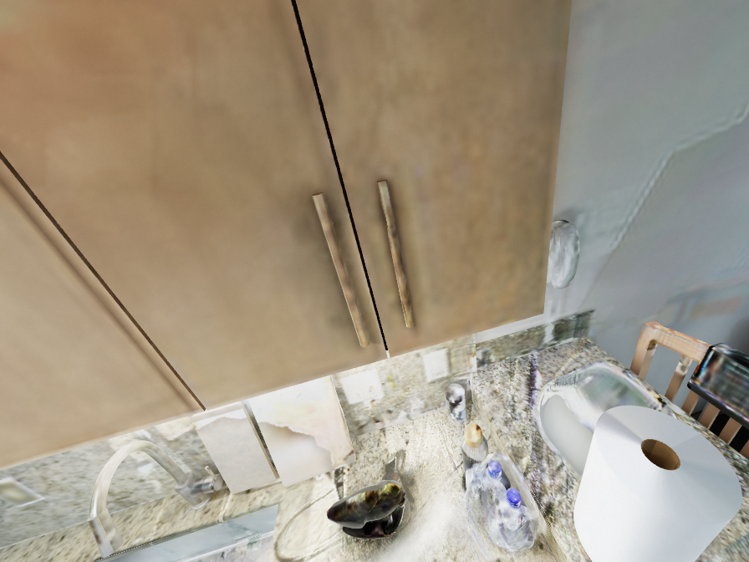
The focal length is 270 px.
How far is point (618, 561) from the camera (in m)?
0.440
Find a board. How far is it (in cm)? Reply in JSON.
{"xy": [236, 449], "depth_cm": 78.2}
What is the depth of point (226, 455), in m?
0.782
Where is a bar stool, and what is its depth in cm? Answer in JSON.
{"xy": [646, 349], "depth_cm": 89.4}
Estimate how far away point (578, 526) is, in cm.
53.0
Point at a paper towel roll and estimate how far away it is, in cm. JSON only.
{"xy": [645, 477], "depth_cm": 37.2}
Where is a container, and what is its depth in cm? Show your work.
Location: (473, 449)
Endpoints: (471, 423), (477, 465)
Apparent size = sqrt((477 - 471)^2 + (465 - 423)^2) = 42 px
Physical size: about 9.8 cm
Depth = focal length * physical size / apparent size = 270 * 9.8 / 42 = 63.0 cm
